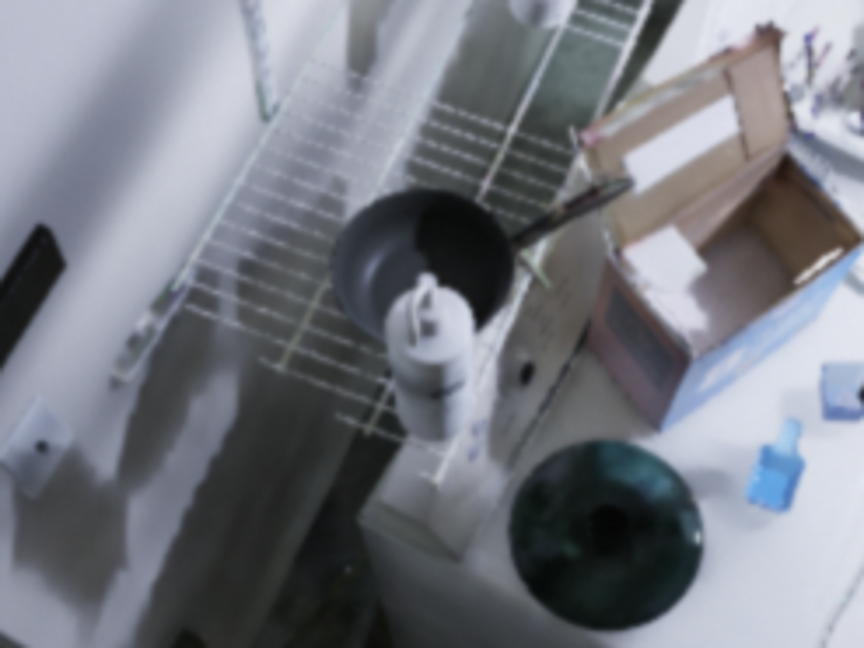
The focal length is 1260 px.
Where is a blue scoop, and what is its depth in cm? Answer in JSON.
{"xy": [771, 492], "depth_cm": 162.1}
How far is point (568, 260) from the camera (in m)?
1.624
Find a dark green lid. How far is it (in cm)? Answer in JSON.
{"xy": [599, 555], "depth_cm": 155.4}
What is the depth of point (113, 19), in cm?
106.2
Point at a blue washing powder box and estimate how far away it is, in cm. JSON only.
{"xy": [746, 208], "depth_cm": 167.4}
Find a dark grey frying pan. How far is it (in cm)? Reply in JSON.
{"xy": [445, 229], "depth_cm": 139.9}
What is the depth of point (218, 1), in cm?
124.0
